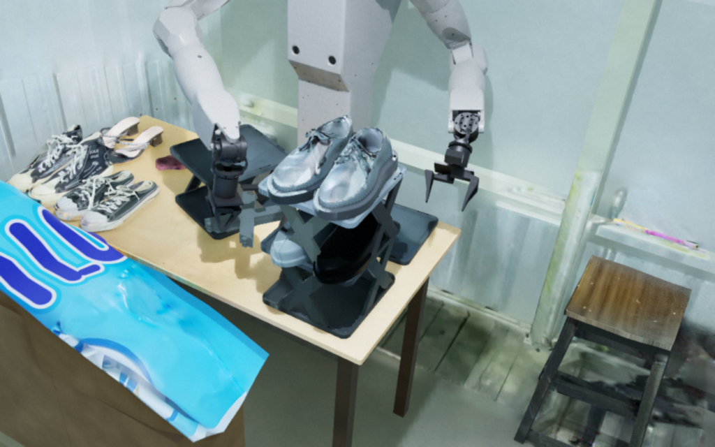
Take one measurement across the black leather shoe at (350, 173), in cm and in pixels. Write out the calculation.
Physical span ≈ 11.7 cm
Endpoints: (334, 163), (379, 193)
Span in pixels = √((379 - 334)² + (193 - 163)²) = 54 px
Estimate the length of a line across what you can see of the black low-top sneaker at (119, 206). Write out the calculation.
Physical span ≈ 10.2 cm
Endpoints: (107, 192), (130, 219)
Span in pixels = √((130 - 107)² + (219 - 192)²) = 35 px
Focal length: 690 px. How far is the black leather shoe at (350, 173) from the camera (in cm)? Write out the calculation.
Depth = focal length × physical span / span in pixels = 690 × 11.7 / 54 = 149.5 cm
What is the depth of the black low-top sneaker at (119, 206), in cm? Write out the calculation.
Depth = focal length × physical span / span in pixels = 690 × 10.2 / 35 = 201.1 cm
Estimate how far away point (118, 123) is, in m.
2.326
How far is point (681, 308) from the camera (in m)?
2.053
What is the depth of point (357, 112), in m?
2.109
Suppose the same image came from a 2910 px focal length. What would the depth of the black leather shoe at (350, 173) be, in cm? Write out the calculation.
Depth = focal length × physical span / span in pixels = 2910 × 11.7 / 54 = 630.5 cm
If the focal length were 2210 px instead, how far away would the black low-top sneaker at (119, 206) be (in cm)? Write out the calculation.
Depth = focal length × physical span / span in pixels = 2210 × 10.2 / 35 = 644.1 cm
